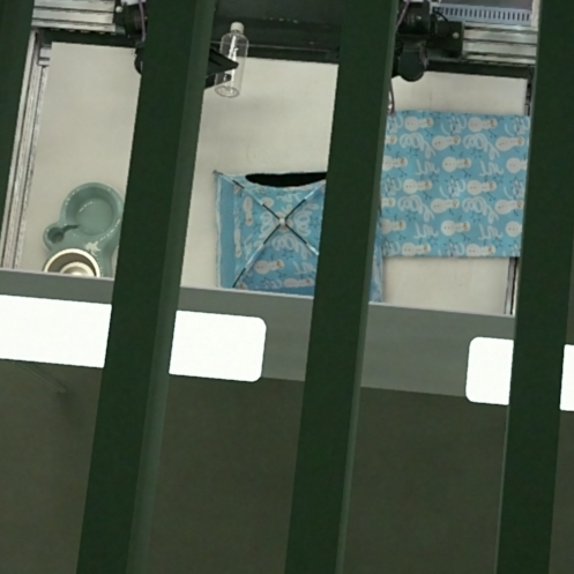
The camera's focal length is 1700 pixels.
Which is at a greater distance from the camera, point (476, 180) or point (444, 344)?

My answer is point (476, 180).

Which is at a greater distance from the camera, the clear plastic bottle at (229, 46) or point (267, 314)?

My answer is the clear plastic bottle at (229, 46).

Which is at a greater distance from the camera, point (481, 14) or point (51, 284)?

My answer is point (481, 14).

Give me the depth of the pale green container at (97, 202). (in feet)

Its depth is about 12.8 feet.

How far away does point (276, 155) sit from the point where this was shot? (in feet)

Its depth is about 12.8 feet.

